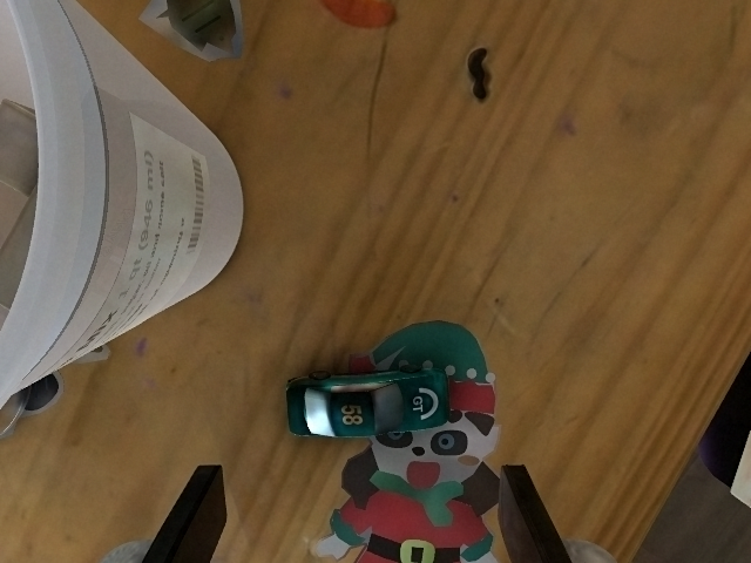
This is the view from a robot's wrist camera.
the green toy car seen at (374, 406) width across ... 2.7 centimeters
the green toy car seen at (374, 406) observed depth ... 18.6 centimeters
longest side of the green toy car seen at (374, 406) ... 6.9 centimeters
